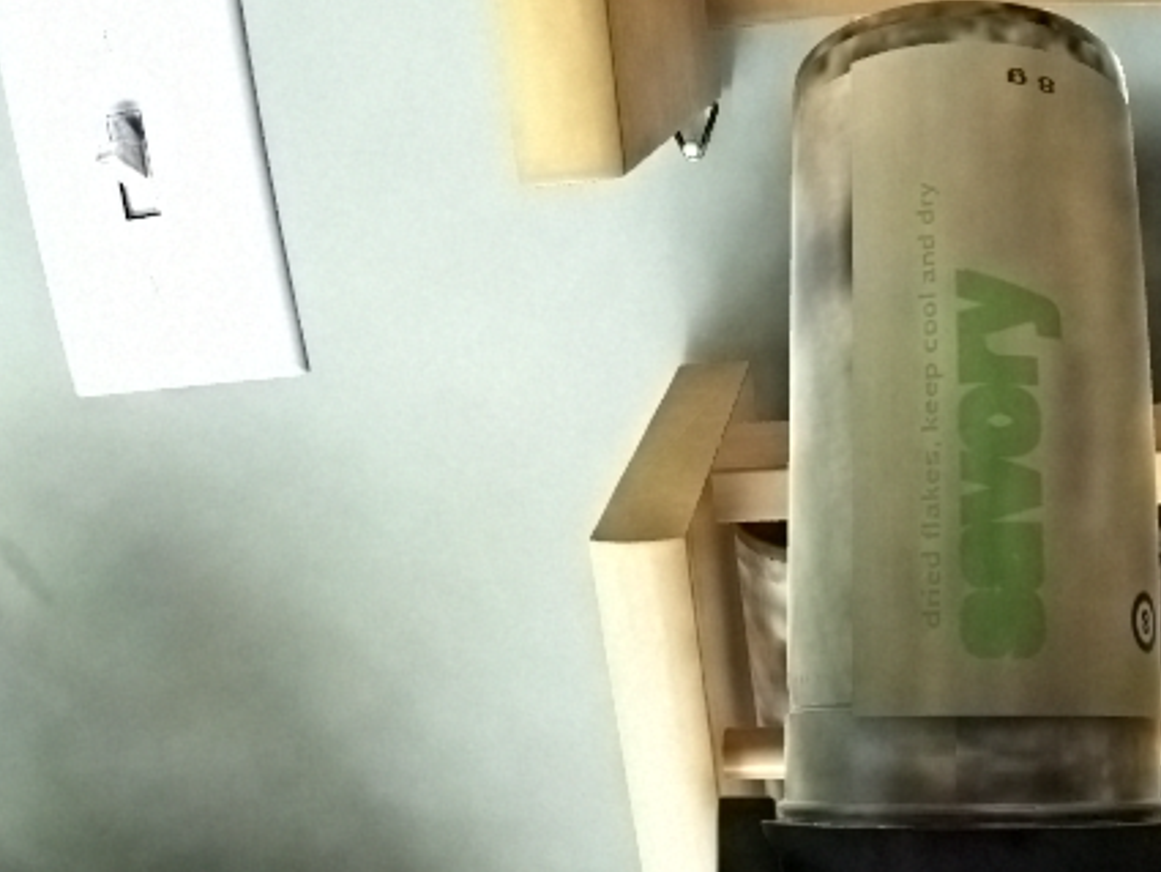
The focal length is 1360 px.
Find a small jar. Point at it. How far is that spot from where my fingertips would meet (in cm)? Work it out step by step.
Where the fingertips would meet: pixel (948, 858), depth ≈ 16.9 cm
Small jar: pixel (1014, 274), depth ≈ 14.5 cm
Forward = object depth − fingertip depth = 14.5 − 16.9 = -2.4 cm
Right of the fingertips ≈ 0.4 cm
Down from the fingertips ≈ -7.0 cm
Total distance = √(forward² + right² + down²) = √((-2.4)² + 0.4² + (-7.0)²) = 7.4 cm
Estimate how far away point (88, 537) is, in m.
0.34
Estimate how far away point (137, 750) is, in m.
0.37
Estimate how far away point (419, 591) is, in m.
0.34
